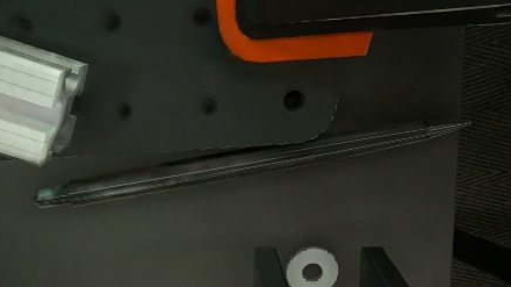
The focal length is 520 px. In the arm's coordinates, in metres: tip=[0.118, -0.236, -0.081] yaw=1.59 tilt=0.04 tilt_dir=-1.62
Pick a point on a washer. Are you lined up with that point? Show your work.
Washer: at (307, 255)
Where the gripper would land: (316, 257)
Error right in the image ≈ -0.004 m
Error up in the image ≈ 0.001 m
Image right, in the arm's axes = (cos(yaw), sin(yaw)) = (cos(1.59), sin(1.59)) = (-0.019, 1.000)
Image up, in the arm's axes = (-sin(yaw), cos(yaw)) = (-1.000, -0.019)
Move = error right × image right + error up × image up = -0.004 × (-0.019, 1.000) + 0.001 × (-1.000, -0.019) = (-0.001, -0.004) m
Target = tip + move = (0.118, -0.236) + (-0.001, -0.004) = (0.117, -0.240) m
Distance to move = √((-0.001)² + (-0.004)²) = 0.004 m
Lined up (within 0.02 m)? 0.004 < 0.02, so yes
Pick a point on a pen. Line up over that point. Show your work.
Pen: at (139, 180)
Where the gripper would land: (316, 257)
Error right in the image ≈ -0.057 m
Error up in the image ≈ 0.032 m
Image right, in the arm's axes = (cos(yaw), sin(yaw)) = (cos(1.59), sin(1.59)) = (-0.019, 1.000)
Image up, in the arm's axes = (-sin(yaw), cos(yaw)) = (-1.000, -0.019)
Move = error right × image right + error up × image up = -0.057 × (-0.019, 1.000) + 0.032 × (-1.000, -0.019) = (-0.031, -0.058) m
Target = tip + move = (0.118, -0.236) + (-0.031, -0.058) = (0.087, -0.294) m
Distance to move = √((-0.031)² + (-0.058)²) = 0.066 m
Lined up before moving (within 0.02 m)? 0.066 ≥ 0.02, so no
